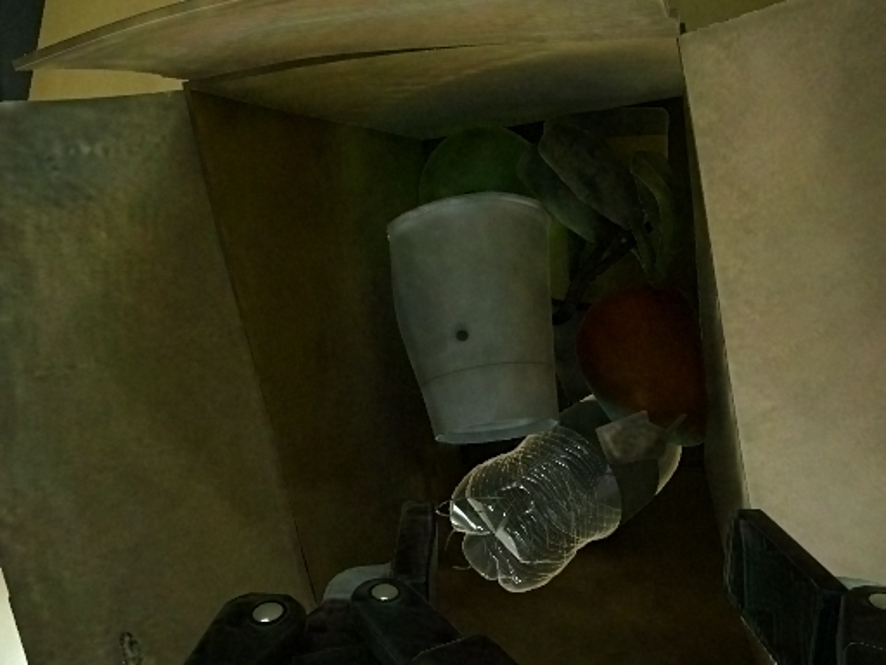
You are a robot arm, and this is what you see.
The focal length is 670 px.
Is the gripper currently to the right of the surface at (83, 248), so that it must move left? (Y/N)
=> Y.
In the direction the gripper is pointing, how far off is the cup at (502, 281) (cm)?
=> 15.1
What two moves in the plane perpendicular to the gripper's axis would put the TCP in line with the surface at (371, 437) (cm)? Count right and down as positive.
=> (-6.8, 3.2)
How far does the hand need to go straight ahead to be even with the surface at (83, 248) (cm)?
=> 6.4
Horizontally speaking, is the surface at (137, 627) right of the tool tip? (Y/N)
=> N.
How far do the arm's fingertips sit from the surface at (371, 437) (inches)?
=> 6.9
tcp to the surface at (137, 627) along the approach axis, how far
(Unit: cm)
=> 4.7
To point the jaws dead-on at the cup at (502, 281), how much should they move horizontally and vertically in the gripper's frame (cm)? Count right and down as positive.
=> (-0.6, -4.4)
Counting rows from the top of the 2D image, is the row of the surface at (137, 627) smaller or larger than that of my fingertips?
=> Larger.
